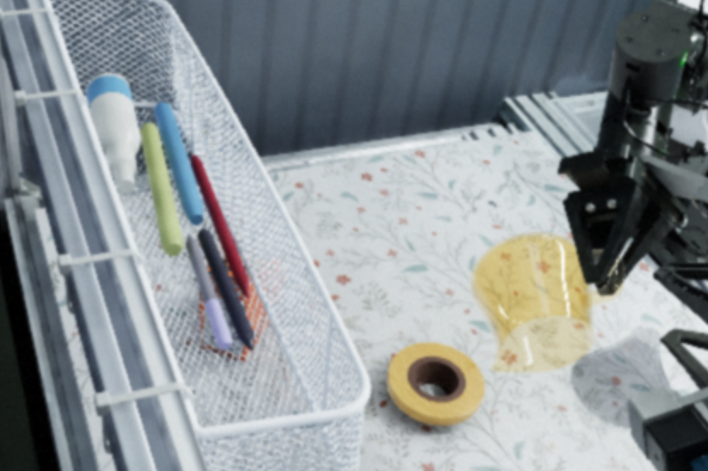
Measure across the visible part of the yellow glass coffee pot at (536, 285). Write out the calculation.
Real size ≈ 11.7 cm
Edges: (546, 232), (546, 372)
Size in the image = 372 − 232 = 140 px
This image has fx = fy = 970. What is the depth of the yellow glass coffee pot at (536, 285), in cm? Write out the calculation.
Depth = focal length × real size ÷ size in the image = 970 × 11.7 ÷ 140 = 81.1 cm
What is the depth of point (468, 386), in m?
0.99
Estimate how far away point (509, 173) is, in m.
1.32
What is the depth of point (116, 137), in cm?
65.1
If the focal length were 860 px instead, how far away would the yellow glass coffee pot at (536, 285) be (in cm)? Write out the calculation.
Depth = focal length × real size ÷ size in the image = 860 × 11.7 ÷ 140 = 71.9 cm
